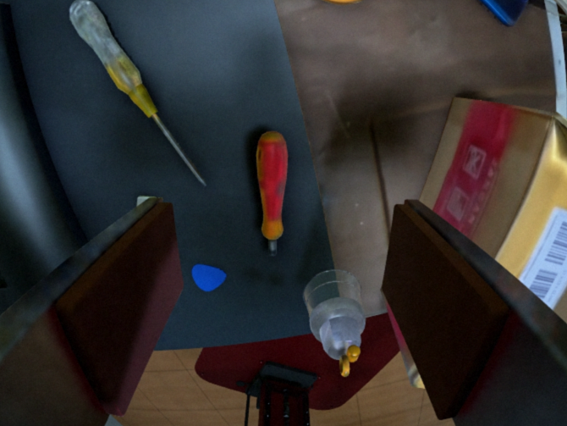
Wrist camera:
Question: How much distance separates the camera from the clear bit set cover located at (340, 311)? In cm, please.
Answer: 22.2 cm

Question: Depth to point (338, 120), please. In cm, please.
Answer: 21.2 cm

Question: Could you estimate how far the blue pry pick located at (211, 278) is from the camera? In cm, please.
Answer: 26.3 cm

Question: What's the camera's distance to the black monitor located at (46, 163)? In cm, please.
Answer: 21.0 cm

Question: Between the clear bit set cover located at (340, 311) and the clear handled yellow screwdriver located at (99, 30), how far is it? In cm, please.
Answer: 26.2 cm

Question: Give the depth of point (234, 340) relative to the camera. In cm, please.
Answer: 29.8 cm

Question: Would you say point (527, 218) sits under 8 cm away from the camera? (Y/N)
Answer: N

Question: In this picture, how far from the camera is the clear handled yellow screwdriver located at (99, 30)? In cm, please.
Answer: 16.3 cm

